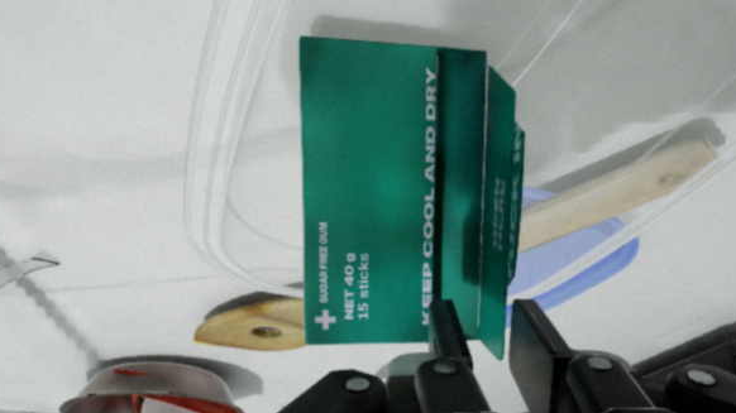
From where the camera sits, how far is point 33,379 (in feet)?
1.57

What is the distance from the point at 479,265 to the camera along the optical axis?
189 mm

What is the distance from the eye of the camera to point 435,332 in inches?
5.73

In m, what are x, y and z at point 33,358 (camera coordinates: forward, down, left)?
(0.436, 0.109, 0.239)

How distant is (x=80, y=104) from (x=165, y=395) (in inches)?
11.08

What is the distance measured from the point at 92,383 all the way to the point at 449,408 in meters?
0.40

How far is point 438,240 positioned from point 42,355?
362 mm

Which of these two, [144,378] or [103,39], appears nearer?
[103,39]

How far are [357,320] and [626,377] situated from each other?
0.09 m

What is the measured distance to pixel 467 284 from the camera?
0.624 feet

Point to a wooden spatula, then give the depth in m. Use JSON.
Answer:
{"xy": [283, 311], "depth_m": 0.329}

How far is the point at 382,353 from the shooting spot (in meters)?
0.44

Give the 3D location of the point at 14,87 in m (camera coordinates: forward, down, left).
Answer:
(0.205, -0.040, 0.118)

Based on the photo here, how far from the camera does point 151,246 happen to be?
29.9 centimetres

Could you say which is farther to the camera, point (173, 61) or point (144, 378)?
point (144, 378)

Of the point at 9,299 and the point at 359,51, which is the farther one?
the point at 9,299

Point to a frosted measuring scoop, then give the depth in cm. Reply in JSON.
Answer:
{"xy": [154, 411], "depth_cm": 45.3}

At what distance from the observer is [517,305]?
0.16 meters

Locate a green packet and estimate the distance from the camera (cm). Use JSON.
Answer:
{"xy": [412, 140], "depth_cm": 17.8}

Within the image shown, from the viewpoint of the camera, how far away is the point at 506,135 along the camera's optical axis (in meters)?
0.17
